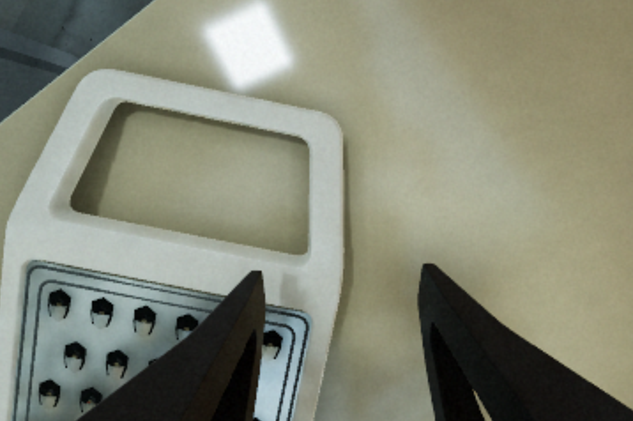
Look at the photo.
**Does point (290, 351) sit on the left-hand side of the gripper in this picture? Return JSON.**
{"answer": true}

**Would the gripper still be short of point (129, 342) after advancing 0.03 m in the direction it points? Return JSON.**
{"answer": false}

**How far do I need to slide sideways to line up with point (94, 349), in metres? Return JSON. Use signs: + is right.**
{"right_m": -0.084}

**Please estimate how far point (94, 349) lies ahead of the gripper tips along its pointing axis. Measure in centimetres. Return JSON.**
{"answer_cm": 1.2}

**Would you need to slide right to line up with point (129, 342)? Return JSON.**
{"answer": false}

